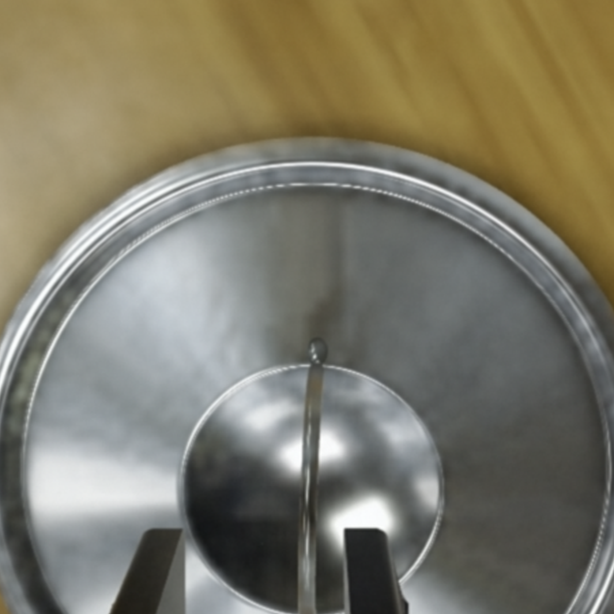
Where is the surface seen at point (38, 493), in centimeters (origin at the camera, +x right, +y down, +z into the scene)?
(-4.9, 3.4, 18.8)

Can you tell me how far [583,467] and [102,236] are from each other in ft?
0.31

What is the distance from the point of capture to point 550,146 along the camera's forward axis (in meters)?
0.18

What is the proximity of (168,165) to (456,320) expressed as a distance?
5.7 centimetres

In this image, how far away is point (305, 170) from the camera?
0.18m

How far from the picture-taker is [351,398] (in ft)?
0.59

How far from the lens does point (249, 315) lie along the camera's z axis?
178 millimetres

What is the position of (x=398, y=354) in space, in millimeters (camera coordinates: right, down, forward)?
(16, 8, 178)

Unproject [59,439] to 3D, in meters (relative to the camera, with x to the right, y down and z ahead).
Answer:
(-0.044, 0.024, 0.186)

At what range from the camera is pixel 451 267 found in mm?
180

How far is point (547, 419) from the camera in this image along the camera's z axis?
18.3 centimetres

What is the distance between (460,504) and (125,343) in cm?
6.5

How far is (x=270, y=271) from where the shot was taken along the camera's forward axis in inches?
7.04

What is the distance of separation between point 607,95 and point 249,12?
6.3cm

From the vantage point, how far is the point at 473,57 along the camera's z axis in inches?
6.99

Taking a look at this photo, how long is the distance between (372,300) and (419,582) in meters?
0.05

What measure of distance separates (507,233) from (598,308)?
21 mm

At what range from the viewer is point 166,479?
0.18 m
